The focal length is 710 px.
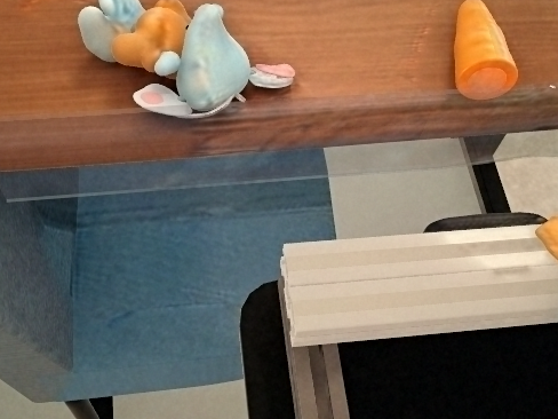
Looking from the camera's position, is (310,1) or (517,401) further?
(310,1)

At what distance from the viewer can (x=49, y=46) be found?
0.37m

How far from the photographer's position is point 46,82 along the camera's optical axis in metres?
0.36

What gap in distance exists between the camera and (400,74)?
0.38 metres

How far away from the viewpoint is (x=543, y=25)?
40.4 cm

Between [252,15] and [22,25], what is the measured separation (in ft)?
0.40

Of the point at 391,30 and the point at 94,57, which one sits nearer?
the point at 94,57

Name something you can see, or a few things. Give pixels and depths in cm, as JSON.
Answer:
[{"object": "carrot", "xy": [471, 55], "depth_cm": 35.4}, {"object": "light blue plush toy", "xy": [200, 50], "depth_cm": 33.4}]

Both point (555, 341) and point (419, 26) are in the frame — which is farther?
point (419, 26)

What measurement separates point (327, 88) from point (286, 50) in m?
0.03

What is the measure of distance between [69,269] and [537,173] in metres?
0.88

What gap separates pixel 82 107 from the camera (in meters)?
0.35

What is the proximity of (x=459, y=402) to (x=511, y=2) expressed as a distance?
0.23 m

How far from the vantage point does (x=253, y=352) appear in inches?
12.21

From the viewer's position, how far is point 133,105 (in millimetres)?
355

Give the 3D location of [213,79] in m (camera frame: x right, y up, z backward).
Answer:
(-0.031, 0.062, -0.337)

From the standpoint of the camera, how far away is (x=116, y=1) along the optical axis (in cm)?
34.6

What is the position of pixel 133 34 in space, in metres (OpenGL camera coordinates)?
(-0.071, 0.085, -0.344)
